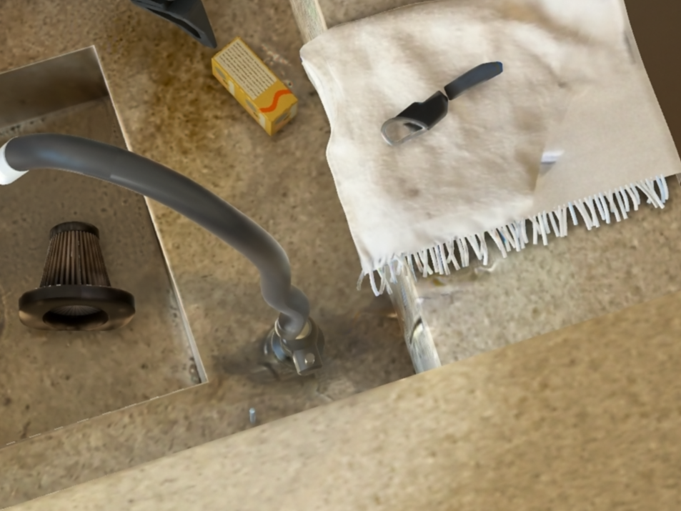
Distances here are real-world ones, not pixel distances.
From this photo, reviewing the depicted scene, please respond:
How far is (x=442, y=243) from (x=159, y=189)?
38.1 cm

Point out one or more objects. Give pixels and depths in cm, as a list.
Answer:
- white towel [554,36]: 150.7 cm
- small yellow box [246,87]: 160.8 cm
- sink [48,90]: 172.2 cm
- dark grey tap [163,189]: 113.5 cm
- brown pleated cone filter [77,279]: 168.1 cm

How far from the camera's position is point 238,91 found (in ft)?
5.306

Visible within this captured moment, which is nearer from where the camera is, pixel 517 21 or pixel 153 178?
pixel 153 178

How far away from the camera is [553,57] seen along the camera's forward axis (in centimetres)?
150.7

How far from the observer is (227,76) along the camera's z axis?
1.610 meters

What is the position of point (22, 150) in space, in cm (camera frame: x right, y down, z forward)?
(-19.6, -6.5, 114.8)

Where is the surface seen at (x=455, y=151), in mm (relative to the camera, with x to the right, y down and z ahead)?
(92, -83, 1487)

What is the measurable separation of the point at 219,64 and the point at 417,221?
10.27 inches

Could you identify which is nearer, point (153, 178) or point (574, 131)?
point (153, 178)

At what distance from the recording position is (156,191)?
3.720 ft

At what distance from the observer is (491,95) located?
1.504 m

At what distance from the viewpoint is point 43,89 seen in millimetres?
1717

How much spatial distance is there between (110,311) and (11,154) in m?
0.542

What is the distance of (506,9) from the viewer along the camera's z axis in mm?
1503

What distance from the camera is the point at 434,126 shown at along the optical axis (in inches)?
58.66

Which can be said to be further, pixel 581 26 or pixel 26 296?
pixel 26 296

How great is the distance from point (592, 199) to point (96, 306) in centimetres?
47.1
